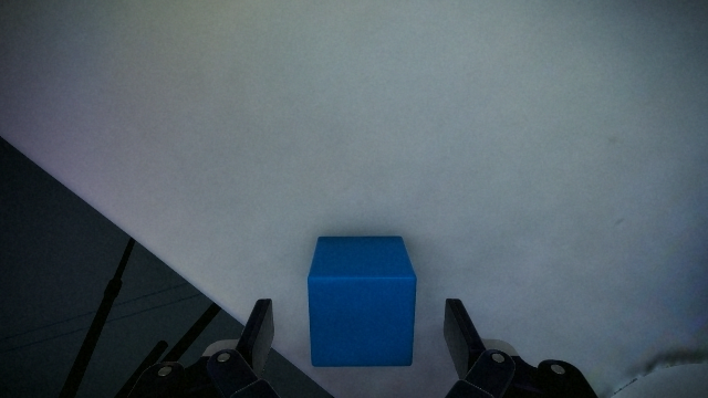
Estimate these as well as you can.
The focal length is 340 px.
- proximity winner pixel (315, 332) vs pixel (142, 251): Pixel (315, 332)
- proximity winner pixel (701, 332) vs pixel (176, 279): Pixel (701, 332)
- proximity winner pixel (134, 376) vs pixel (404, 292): Pixel (404, 292)
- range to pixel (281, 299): 21.3cm
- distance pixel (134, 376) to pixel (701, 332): 72.8cm
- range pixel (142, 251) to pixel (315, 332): 106.1cm
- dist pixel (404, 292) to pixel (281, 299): 9.1cm
